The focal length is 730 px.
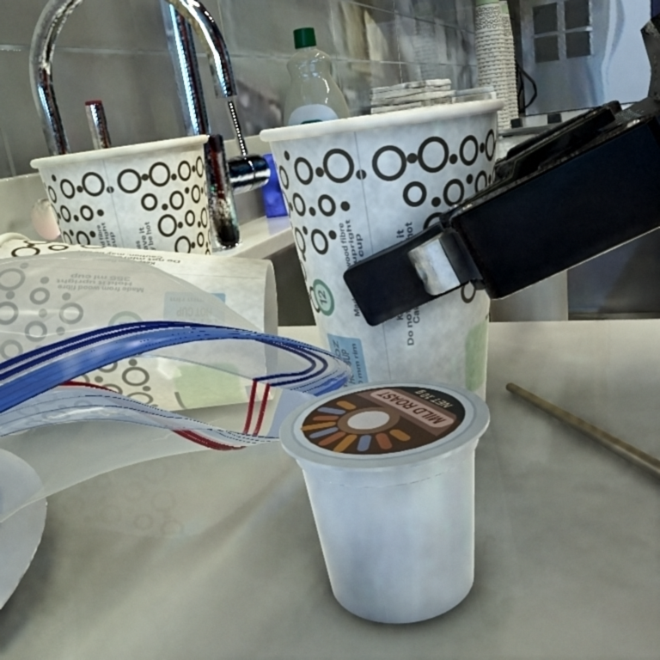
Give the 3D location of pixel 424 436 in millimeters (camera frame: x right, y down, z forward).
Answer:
(21, 24, 165)

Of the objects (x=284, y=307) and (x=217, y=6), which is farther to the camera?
(x=217, y=6)

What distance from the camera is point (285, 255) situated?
831mm

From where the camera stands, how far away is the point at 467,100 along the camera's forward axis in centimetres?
170.4

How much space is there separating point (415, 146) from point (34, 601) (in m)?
0.176

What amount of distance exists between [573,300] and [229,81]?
22.98 inches

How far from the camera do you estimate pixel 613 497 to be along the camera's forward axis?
0.707ft

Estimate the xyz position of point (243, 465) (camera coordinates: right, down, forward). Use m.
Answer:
(-0.032, 0.050, 0.269)

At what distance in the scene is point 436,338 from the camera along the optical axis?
0.258 m

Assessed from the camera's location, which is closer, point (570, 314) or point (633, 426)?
point (633, 426)

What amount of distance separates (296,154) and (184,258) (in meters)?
0.086

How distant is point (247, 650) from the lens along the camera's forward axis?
17.4 centimetres

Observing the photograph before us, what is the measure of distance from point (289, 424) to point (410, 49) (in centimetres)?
169.9

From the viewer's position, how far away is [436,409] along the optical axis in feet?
0.583

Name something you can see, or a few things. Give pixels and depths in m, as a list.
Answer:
- dish soap bottle (302, 96): 0.981 m
- wooden chopstick (587, 428): 0.251 m
- white coffee pod (396, 548): 0.166 m

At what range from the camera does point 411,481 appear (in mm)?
159

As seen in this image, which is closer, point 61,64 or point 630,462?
point 630,462

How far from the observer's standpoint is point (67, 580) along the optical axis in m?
0.212
